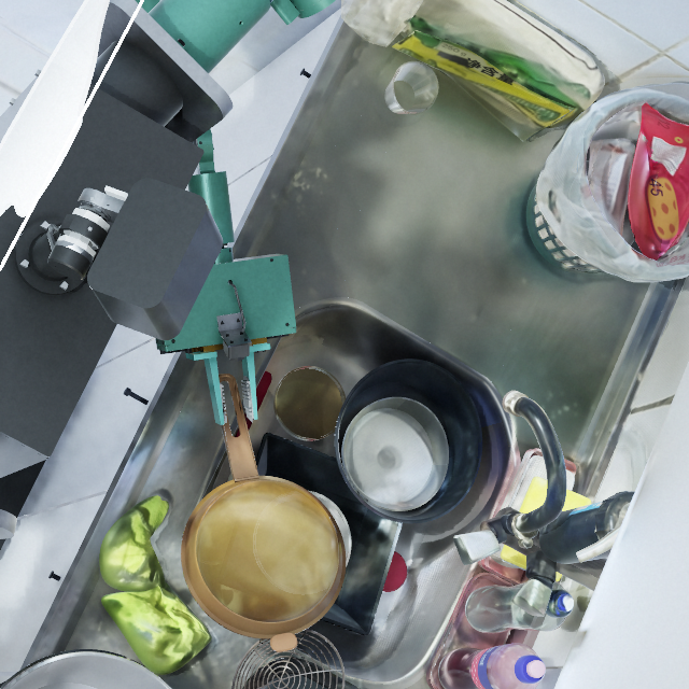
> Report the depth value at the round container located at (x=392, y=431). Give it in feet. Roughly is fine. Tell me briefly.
9 feet.
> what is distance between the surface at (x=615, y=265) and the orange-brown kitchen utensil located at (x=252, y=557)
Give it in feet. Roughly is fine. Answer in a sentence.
It comes to 2 feet.
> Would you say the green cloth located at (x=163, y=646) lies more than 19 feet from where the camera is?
no
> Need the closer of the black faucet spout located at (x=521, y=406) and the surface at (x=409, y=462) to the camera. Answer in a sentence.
The black faucet spout located at (x=521, y=406) is closer.
